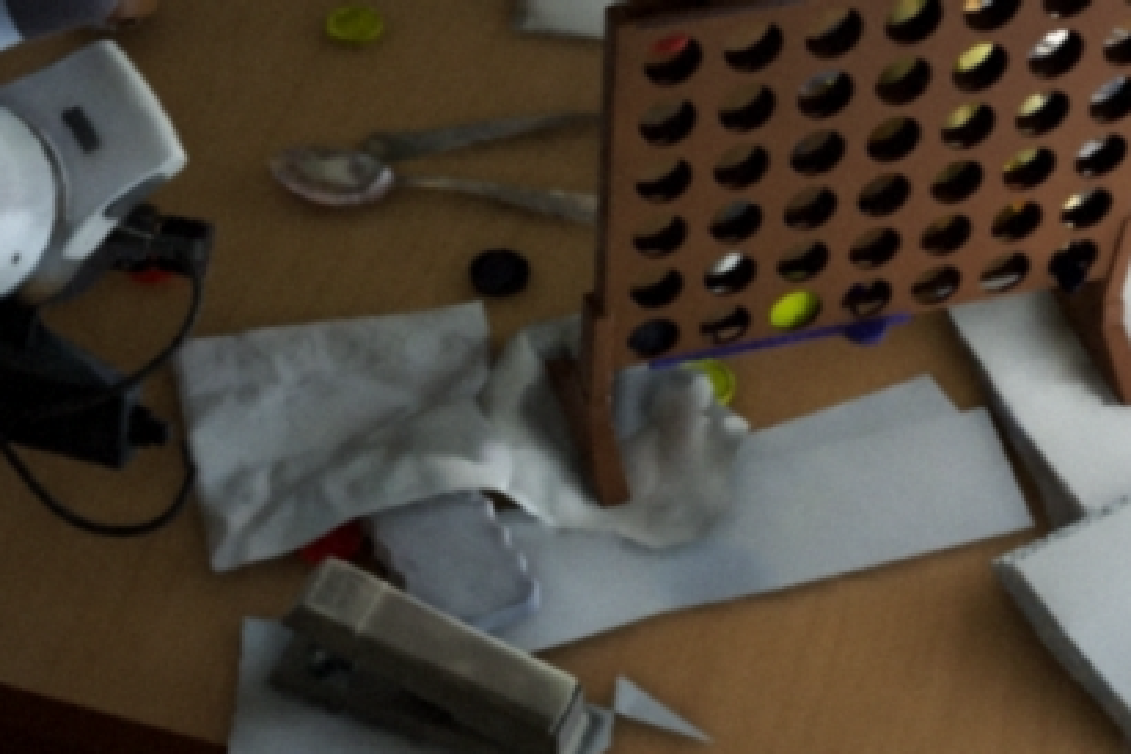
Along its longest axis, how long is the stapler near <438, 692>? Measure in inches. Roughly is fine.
5
